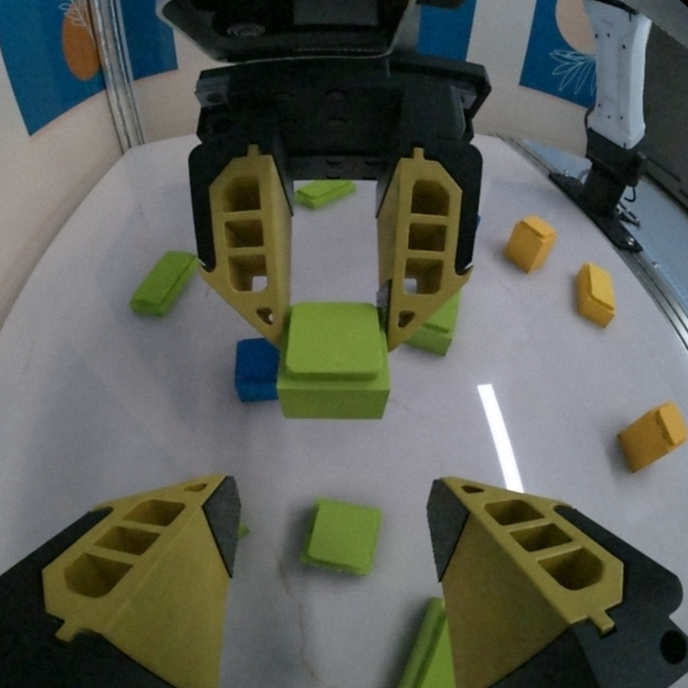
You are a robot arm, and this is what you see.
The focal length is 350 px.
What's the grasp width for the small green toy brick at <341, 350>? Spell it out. Thirty-one millimetres.
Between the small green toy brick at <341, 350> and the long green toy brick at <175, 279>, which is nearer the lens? The small green toy brick.
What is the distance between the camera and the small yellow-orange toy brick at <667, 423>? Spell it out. One hundred forty-nine millimetres.
